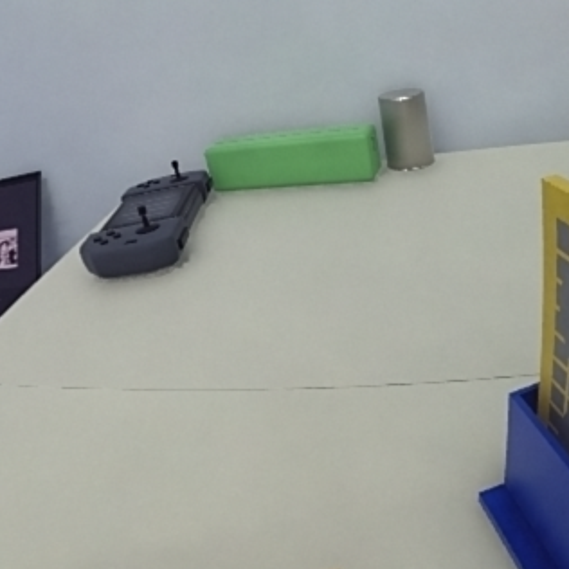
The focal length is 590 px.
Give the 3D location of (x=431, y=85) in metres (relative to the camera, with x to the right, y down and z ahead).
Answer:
(0.164, -0.217, 0.616)

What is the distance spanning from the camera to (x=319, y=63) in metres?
0.631

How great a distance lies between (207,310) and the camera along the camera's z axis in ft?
1.412

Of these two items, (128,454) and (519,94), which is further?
(519,94)

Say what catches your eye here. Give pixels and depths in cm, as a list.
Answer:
- silver metal cylinder (411, 148): 59.6 cm
- light green case (292, 159): 61.6 cm
- dark grey handheld controller (137, 242): 49.7 cm

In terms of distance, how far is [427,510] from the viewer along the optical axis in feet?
0.772

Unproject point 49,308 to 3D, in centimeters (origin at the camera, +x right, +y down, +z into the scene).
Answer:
(-20.3, 2.3, 48.7)

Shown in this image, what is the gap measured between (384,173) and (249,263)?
0.213 metres

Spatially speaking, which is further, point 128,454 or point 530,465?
point 128,454

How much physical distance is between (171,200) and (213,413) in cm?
31.6

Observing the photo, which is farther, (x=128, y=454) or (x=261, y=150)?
(x=261, y=150)

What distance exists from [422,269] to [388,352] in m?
0.100

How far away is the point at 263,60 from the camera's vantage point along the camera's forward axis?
0.641m

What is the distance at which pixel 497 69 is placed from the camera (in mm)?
590

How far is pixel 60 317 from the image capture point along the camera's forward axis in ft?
1.532

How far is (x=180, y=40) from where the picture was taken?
648mm

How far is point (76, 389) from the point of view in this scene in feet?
1.208

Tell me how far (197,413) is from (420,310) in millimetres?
154
